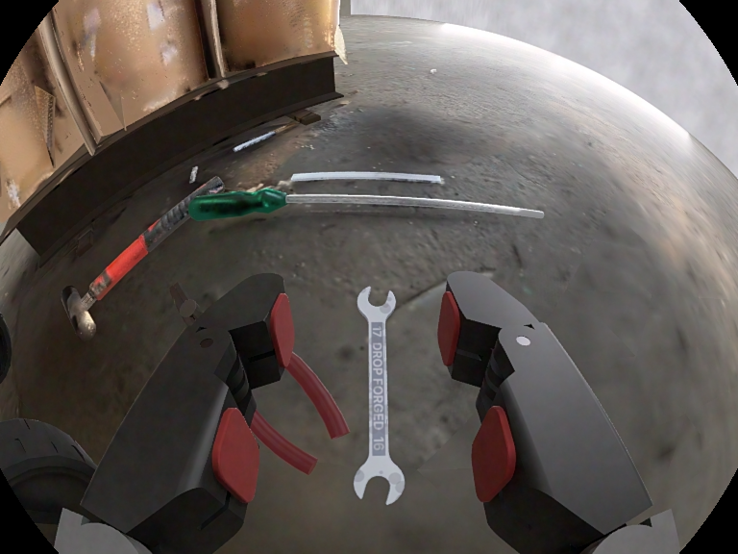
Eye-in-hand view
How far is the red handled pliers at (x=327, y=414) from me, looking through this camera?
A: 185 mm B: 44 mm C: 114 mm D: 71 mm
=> A
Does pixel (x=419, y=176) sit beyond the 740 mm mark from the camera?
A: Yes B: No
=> B
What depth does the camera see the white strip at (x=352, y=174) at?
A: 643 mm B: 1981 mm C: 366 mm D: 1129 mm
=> C
